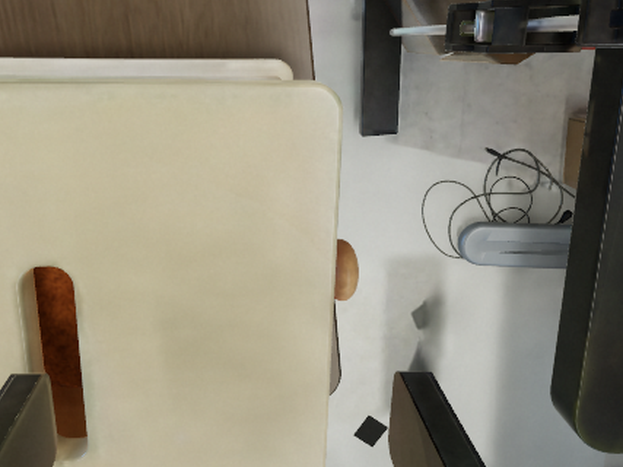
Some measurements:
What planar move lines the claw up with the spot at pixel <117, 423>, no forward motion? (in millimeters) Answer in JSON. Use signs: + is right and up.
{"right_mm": -30, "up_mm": -24}

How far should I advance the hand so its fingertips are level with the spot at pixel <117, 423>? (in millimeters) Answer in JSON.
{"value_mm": 16}

